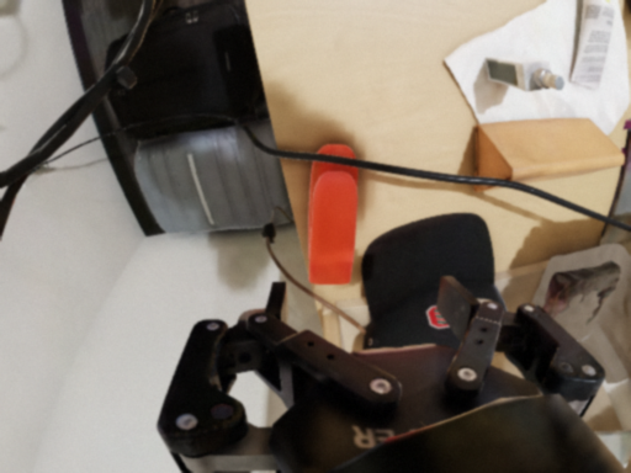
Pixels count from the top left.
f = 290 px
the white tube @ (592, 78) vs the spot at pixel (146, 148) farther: The spot at pixel (146, 148).
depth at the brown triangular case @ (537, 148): 19.0 centimetres.
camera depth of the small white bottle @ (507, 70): 16.6 centimetres.
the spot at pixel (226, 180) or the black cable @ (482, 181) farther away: The spot at pixel (226, 180).
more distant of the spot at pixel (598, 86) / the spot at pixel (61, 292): The spot at pixel (61, 292).
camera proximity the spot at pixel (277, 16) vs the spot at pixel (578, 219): The spot at pixel (277, 16).
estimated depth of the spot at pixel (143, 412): 47.8 centimetres.
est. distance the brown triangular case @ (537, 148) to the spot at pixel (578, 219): 20.8 centimetres.
